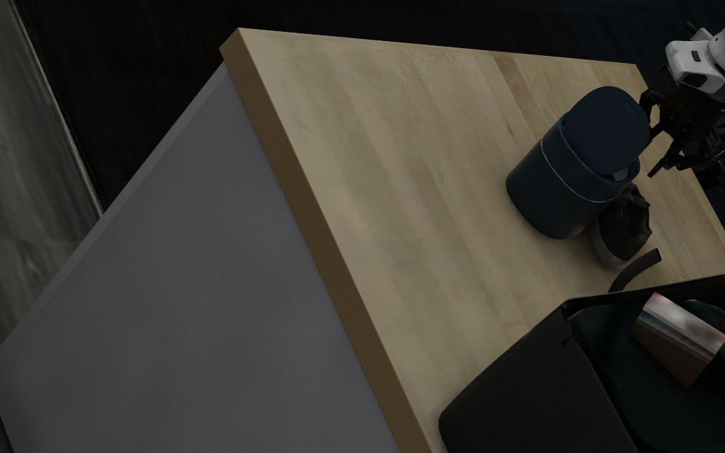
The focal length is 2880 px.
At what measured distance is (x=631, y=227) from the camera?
4.155 m

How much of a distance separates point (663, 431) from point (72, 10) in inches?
81.49

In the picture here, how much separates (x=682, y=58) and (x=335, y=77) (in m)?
0.502

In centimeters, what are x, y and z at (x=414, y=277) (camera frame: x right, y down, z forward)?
(7.1, 6.9, 392.9)

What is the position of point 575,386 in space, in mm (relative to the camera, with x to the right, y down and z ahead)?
(265, 199, 3575)

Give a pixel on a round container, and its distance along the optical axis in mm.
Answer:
(554, 197), 4113 mm

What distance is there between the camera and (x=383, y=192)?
13.149 ft

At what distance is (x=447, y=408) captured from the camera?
12.337 feet

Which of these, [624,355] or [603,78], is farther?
[603,78]

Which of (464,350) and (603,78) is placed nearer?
(464,350)

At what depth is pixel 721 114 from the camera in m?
4.024

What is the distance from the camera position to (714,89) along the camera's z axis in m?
3.972

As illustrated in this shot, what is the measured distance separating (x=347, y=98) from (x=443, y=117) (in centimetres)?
17.6

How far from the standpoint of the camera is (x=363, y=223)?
393.9cm

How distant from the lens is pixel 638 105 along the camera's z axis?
405.1 cm

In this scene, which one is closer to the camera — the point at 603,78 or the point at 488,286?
the point at 488,286

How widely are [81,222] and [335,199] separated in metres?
1.107

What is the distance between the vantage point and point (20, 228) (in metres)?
4.852
